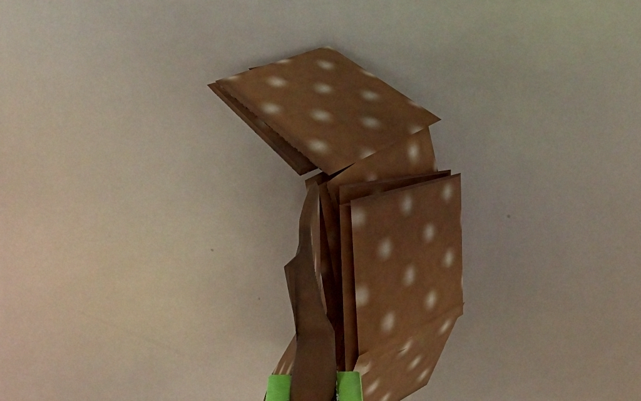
**Question:** depth from camera for the brown polka-dot cloth at pixel x=358, y=215
[m]
**Answer:** ~0.233 m

**Question:** depth from camera for point x=184, y=187
[m]
**Answer:** ~0.362 m

**Question:** Give the depth of point x=580, y=238 relative to the camera. [m]
**Answer:** ~0.370 m

**Question:** Please estimate how far the brown polka-dot cloth at pixel x=358, y=215 lies from point x=184, y=187. [m]
**Answer:** ~0.170 m

**Question:** Which is at less depth: point x=296, y=153 or point x=610, y=200?
**Answer:** point x=296, y=153

**Question:** Is point x=38, y=54 less than 0.2 m from the camera? Answer yes or no.
**Answer:** no

**Question:** Find the distance between point x=359, y=398 and the camera. [m]
**Answer:** ~0.141 m

